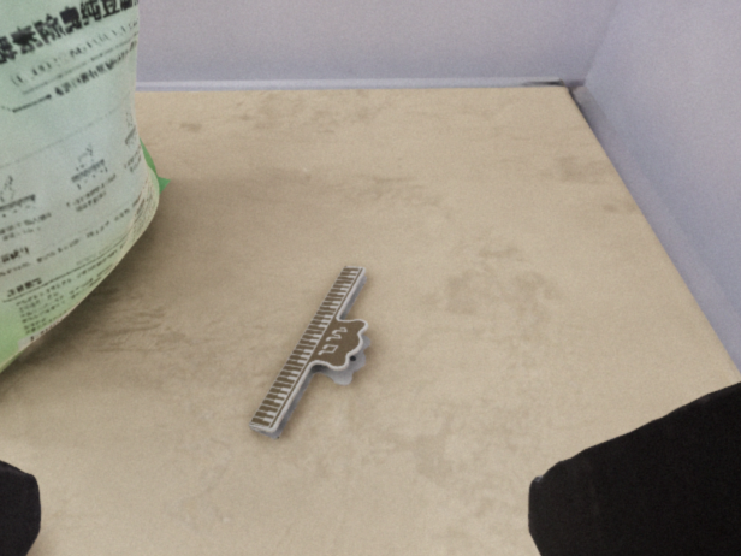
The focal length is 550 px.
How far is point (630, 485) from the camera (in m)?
0.07
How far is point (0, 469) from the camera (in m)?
0.09
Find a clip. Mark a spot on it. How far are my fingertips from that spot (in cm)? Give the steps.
Where the fingertips would meet: pixel (284, 458), depth ≈ 9.7 cm
Clip: pixel (324, 353), depth ≈ 36.0 cm
Forward = object depth - fingertip depth = 36.0 - 9.7 = 26.3 cm
Right of the fingertips ≈ 1.3 cm
Down from the fingertips ≈ 1.2 cm
Total distance = √(forward² + right² + down²) = √(26.3² + 1.3² + 1.2²) = 26.4 cm
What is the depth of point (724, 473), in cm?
5.3
